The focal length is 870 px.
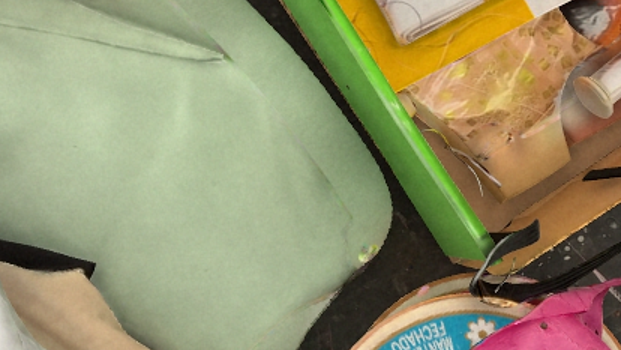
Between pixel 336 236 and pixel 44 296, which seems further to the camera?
pixel 336 236

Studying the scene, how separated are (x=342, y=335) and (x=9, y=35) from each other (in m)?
0.220

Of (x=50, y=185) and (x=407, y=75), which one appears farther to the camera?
(x=407, y=75)

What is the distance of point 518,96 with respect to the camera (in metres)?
0.438

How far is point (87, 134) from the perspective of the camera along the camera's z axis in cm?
38.8

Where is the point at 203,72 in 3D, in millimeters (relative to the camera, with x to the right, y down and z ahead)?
(-50, -47, 404)

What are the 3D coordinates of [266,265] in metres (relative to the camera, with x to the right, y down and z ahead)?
(-0.020, 0.040, 0.388)

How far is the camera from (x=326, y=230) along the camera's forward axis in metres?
0.397

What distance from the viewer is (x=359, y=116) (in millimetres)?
447

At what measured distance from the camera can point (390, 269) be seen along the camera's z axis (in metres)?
0.455

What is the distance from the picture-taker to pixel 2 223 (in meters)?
0.390

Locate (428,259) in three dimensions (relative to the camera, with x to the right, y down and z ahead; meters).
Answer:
(0.061, 0.044, 0.457)

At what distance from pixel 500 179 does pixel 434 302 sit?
10.5 cm

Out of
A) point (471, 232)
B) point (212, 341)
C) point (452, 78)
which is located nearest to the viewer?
point (471, 232)

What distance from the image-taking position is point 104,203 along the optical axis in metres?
0.384

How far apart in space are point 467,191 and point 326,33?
4.90 inches

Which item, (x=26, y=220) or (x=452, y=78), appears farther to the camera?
(x=452, y=78)

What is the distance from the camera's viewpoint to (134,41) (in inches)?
15.99

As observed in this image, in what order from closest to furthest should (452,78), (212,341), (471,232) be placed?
(471,232)
(212,341)
(452,78)

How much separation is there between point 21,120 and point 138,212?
68 mm

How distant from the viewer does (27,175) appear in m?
0.387

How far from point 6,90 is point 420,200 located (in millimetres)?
200

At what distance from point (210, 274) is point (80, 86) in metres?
0.104
